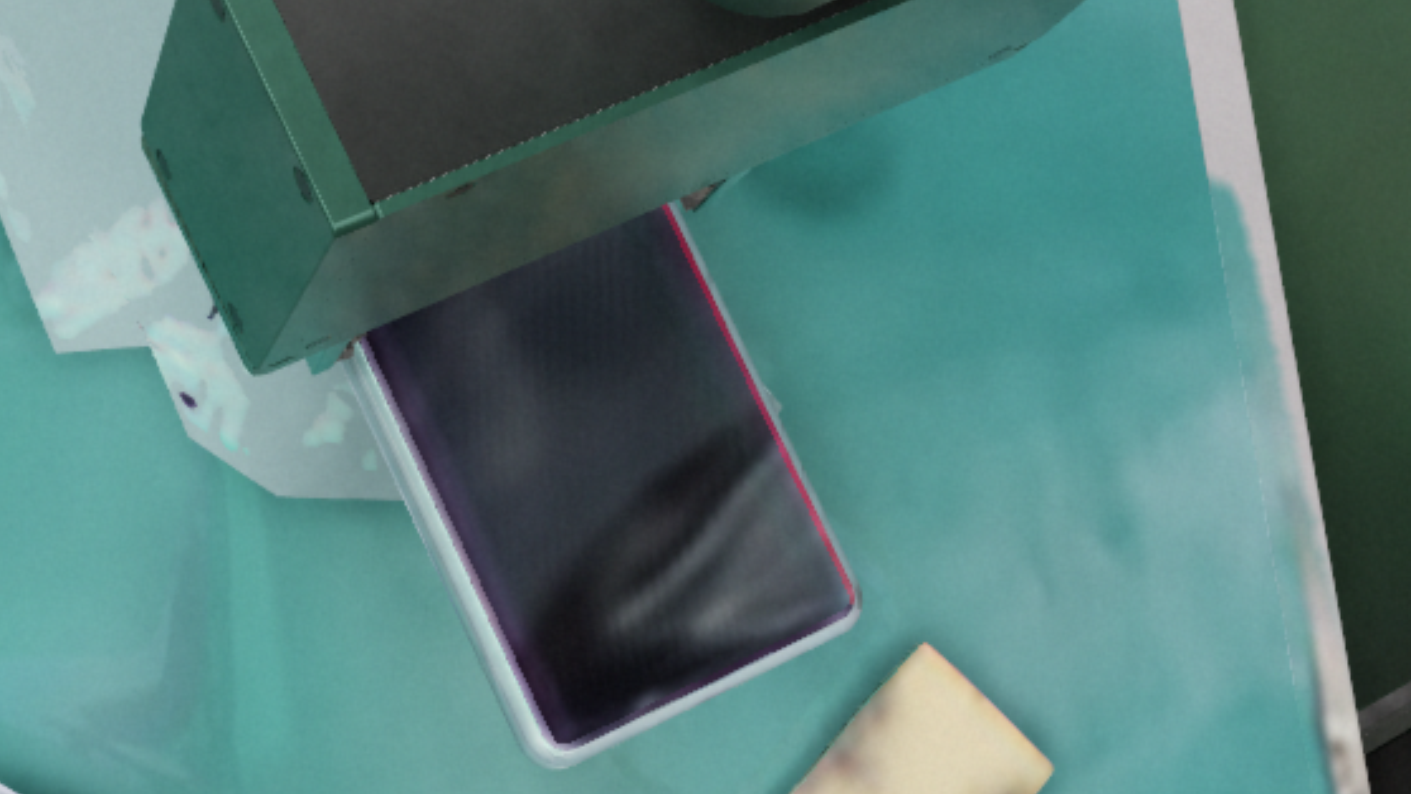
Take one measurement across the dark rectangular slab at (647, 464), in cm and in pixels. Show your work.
Physical size ≈ 7.6 cm
Opposite edges: (435, 565), (773, 406)
Size in pixels = √((773 − 435)² + (565 − 406)²) = 374 px
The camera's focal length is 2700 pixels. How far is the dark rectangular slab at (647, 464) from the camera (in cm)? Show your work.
Distance = focal length × physical size / size in pixels = 2700 × 7.6 / 374 = 54.9 cm
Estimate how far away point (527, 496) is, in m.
0.520
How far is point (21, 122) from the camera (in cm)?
60.1
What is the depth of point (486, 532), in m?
0.516
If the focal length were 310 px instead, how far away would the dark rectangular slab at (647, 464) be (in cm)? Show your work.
Distance = focal length × physical size / size in pixels = 310 × 7.6 / 374 = 6.3 cm
